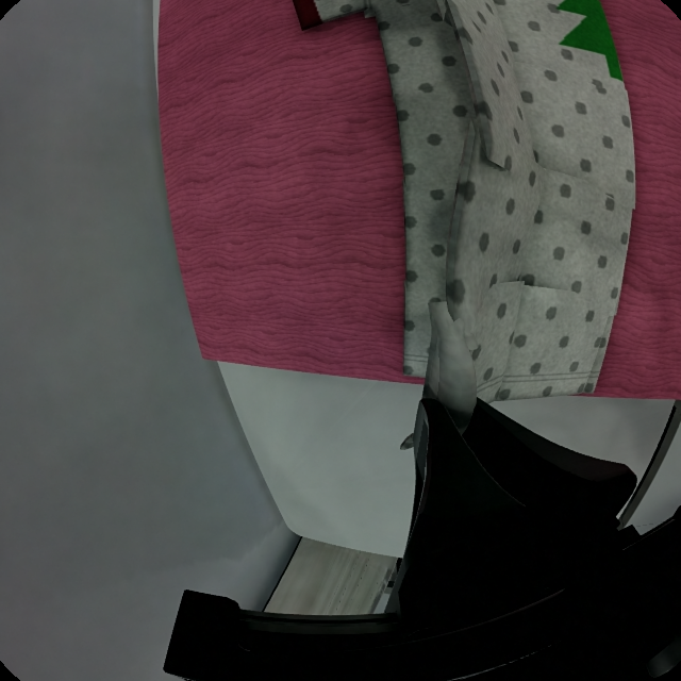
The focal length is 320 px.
The z-distance from the camera to the spot at (464,445) is 0.078 meters.
Comparing how far the spot at (285,540) and the spot at (2,325) are from the camera, the nearer is the spot at (2,325).
In the real scene, the spot at (428,417) and the board @ (234,156) are separated by 0.236 meters, point to point.
The distance from the camera to the spot at (244,5) comes out to 0.152 meters.
The estimated depth of the board @ (234,156) from the camera is 0.217 meters.
The spot at (424,140) is at a depth of 0.166 meters.
From where the picture was taken, the spot at (175,548) is about 0.344 meters away.
The spot at (428,417) has a depth from the camera of 0.096 meters.
